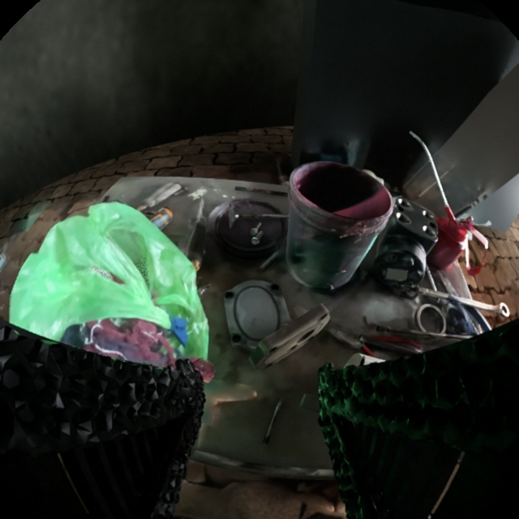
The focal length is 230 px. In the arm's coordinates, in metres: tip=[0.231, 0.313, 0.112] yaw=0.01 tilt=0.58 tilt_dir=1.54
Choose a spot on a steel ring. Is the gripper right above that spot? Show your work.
Steel ring: at (439, 313)
Going straight down, the gripper lands at: (255, 413)
Error right in the picture ≈ 0.295 m
Error up in the picture ≈ 0.109 m
Picture right, in the arm's axes = (cos(yaw), sin(yaw)) = (cos(0.01), sin(0.01)) = (1.000, 0.010)
Picture up, in the arm's axes = (-sin(yaw), cos(yaw)) = (-0.010, 1.000)
Move = error right × picture right + error up × picture up = 0.295 × (1.000, 0.010) + 0.109 × (-0.010, 1.000) = (0.294, 0.112) m
New position = tip + move = (0.231, 0.313) + (0.294, 0.112) = (0.525, 0.425) m
Length of the move = √(0.294² + 0.112²) = 0.315 m
Lined up (within 0.02 m)? 0.315 ≥ 0.02, so no
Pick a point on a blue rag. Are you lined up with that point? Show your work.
Blue rag: at (460, 319)
Going straight down, the gripper lands at: (255, 413)
Error right in the picture ≈ 0.327 m
Error up in the picture ≈ 0.088 m
Picture right, in the arm's axes = (cos(yaw), sin(yaw)) = (cos(0.01), sin(0.01)) = (1.000, 0.010)
Picture up, in the arm's axes = (-sin(yaw), cos(yaw)) = (-0.010, 1.000)
Move = error right × picture right + error up × picture up = 0.327 × (1.000, 0.010) + 0.088 × (-0.010, 1.000) = (0.326, 0.091) m
New position = tip + move = (0.231, 0.313) + (0.326, 0.091) = (0.557, 0.404) m
Length of the move = √(0.326² + 0.091²) = 0.338 m
Lined up (within 0.02 m)? 0.338 ≥ 0.02, so no
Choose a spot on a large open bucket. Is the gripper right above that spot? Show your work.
Large open bucket: at (344, 225)
Going straight down, the gripper lands at: (255, 413)
Error right in the picture ≈ 0.088 m
Error up in the picture ≈ 0.160 m
Picture right, in the arm's axes = (cos(yaw), sin(yaw)) = (cos(0.01), sin(0.01)) = (1.000, 0.010)
Picture up, in the arm's axes = (-sin(yaw), cos(yaw)) = (-0.010, 1.000)
Move = error right × picture right + error up × picture up = 0.088 × (1.000, 0.010) + 0.160 × (-0.010, 1.000) = (0.086, 0.161) m
New position = tip + move = (0.231, 0.313) + (0.086, 0.161) = (0.317, 0.474) m
Length of the move = √(0.086² + 0.161²) = 0.183 m
Lined up (within 0.02 m)? 0.183 ≥ 0.02, so no
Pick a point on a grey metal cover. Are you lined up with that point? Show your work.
Grey metal cover: at (260, 317)
Going straight down, the gripper lands at: (255, 413)
Error right in the picture ≈ 0.006 m
Error up in the picture ≈ 0.118 m
Picture right, in the arm's axes = (cos(yaw), sin(yaw)) = (cos(0.01), sin(0.01)) = (1.000, 0.010)
Picture up, in the arm's axes = (-sin(yaw), cos(yaw)) = (-0.010, 1.000)
Move = error right × picture right + error up × picture up = 0.006 × (1.000, 0.010) + 0.118 × (-0.010, 1.000) = (0.005, 0.118) m
New position = tip + move = (0.231, 0.313) + (0.005, 0.118) = (0.236, 0.431) m
Length of the move = √(0.005² + 0.118²) = 0.118 m
Lined up (within 0.02 m)? 0.118 ≥ 0.02, so no
